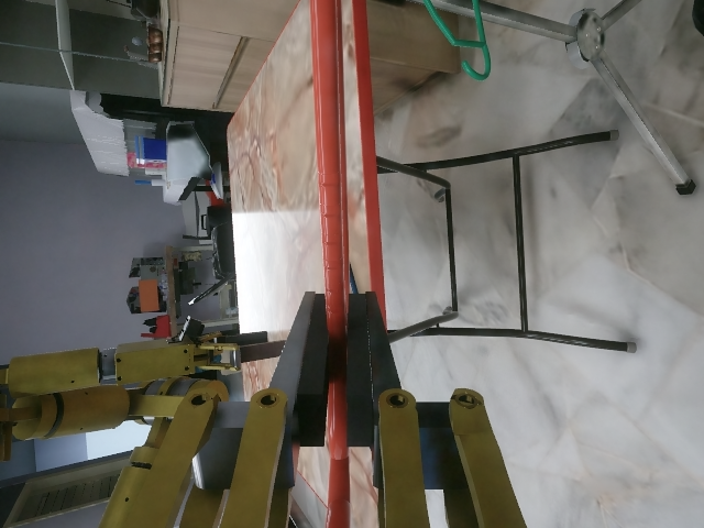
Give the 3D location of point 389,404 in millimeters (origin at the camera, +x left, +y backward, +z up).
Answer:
(-10, -110, -37)

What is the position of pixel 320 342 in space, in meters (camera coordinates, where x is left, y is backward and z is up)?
(0.011, -0.148, -0.028)

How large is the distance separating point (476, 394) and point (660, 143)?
89.9 centimetres

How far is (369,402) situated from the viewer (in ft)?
0.405

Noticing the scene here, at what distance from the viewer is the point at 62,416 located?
549 millimetres

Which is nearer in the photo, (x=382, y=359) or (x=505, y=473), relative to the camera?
(x=505, y=473)

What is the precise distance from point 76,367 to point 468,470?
22.42 inches

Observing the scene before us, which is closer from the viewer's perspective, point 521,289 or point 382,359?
point 382,359

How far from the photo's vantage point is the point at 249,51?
1.180 meters

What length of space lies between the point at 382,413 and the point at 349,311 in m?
0.065

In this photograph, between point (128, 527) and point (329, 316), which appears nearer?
point (128, 527)

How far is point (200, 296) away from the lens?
196.4 centimetres

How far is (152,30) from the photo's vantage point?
3.858 ft

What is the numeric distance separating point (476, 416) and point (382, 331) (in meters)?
0.052

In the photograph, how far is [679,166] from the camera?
2.656 feet

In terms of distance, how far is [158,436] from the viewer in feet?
2.123

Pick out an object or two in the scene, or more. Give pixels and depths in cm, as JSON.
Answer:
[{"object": "wooden cabinet", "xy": [194, 65], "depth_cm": 124.6}, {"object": "metal clothes rack", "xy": [586, 28], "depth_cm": 68.7}, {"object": "green hanger", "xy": [480, 23], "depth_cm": 41.7}]

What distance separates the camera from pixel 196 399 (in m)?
0.113
